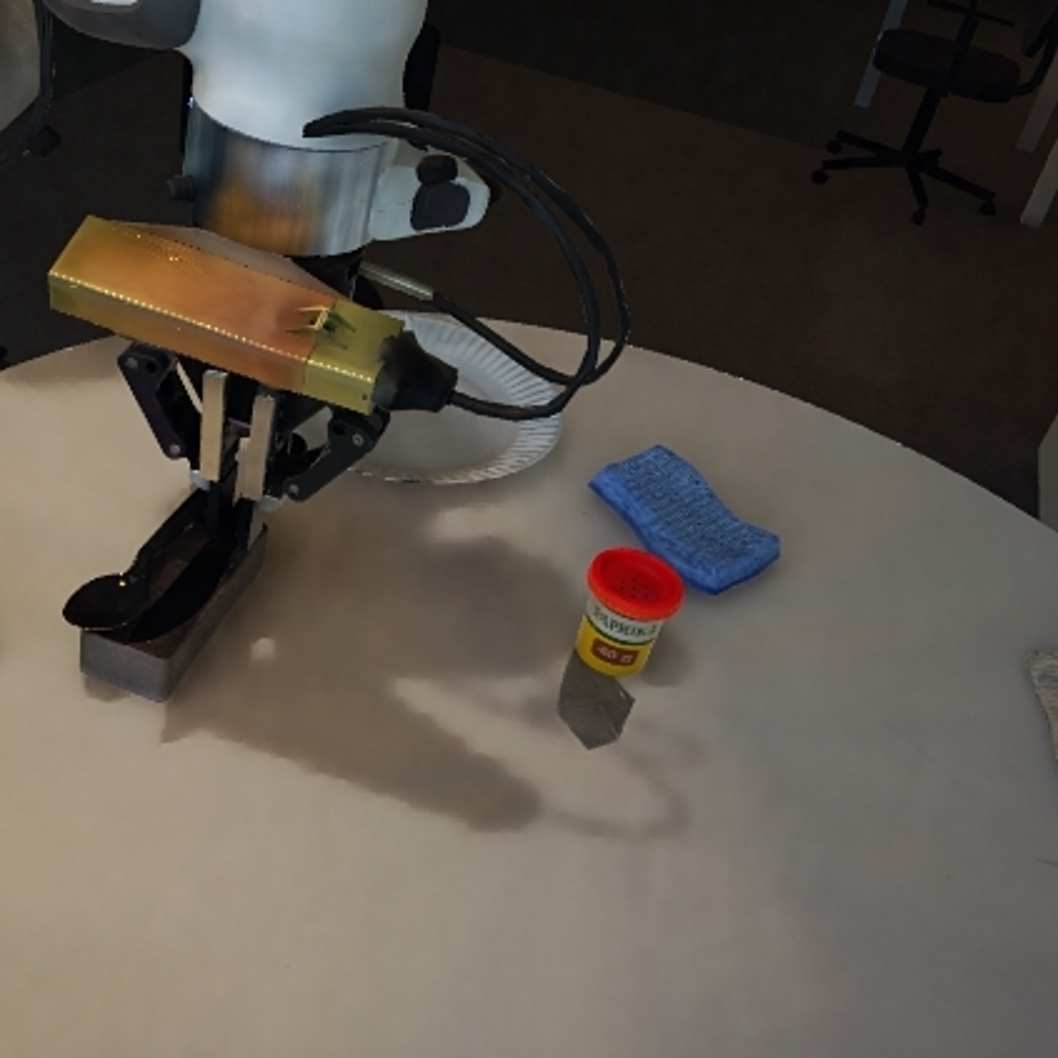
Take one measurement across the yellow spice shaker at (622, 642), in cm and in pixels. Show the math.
True span ≈ 4.0 cm
Edges: (580, 624), (650, 654)
Span in pixels = √((650 - 580)² + (654 - 624)²) = 76 px
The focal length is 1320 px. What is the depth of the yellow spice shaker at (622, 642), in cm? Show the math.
Depth = focal length × true span / span in pixels = 1320 × 4.0 / 76 = 69.5 cm
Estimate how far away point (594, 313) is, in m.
0.482
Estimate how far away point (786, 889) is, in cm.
61.8
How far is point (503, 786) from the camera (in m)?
0.643
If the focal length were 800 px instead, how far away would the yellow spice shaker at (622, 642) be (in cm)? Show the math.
Depth = focal length × true span / span in pixels = 800 × 4.0 / 76 = 42.1 cm
